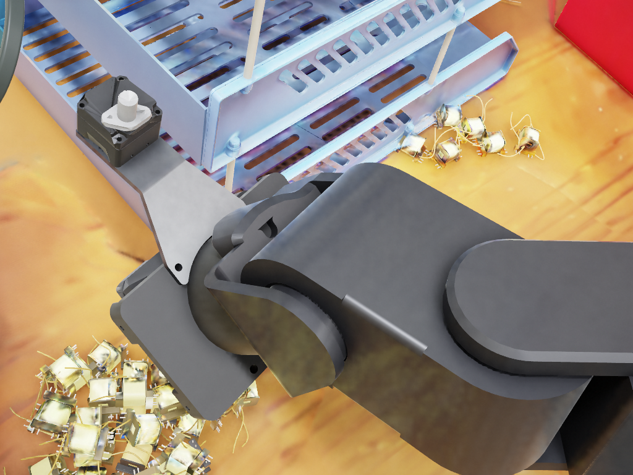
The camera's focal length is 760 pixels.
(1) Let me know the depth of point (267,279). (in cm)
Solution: 25.4
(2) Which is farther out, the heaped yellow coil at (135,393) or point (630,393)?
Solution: heaped yellow coil at (135,393)
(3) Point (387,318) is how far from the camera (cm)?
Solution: 22.7
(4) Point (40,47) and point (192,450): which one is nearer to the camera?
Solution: point (192,450)
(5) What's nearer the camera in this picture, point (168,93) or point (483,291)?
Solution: point (483,291)
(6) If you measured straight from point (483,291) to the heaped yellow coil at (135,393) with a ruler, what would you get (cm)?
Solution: 25.1
